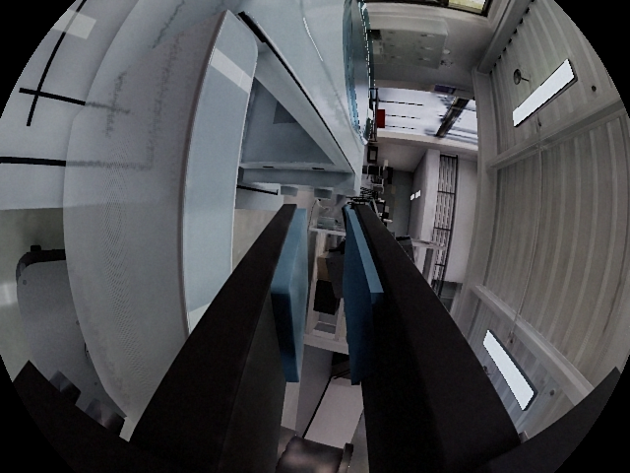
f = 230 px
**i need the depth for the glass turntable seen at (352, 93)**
Around 20.3 cm.

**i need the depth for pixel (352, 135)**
Around 33.5 cm.

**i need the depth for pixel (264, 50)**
Around 9.9 cm.

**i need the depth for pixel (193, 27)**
Around 6.4 cm.

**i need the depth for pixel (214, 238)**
Around 8.8 cm.

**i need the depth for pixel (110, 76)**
Around 11.0 cm.

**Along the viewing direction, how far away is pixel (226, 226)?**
I'd say 9.5 cm.

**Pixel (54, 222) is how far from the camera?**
The depth is 48.1 cm.

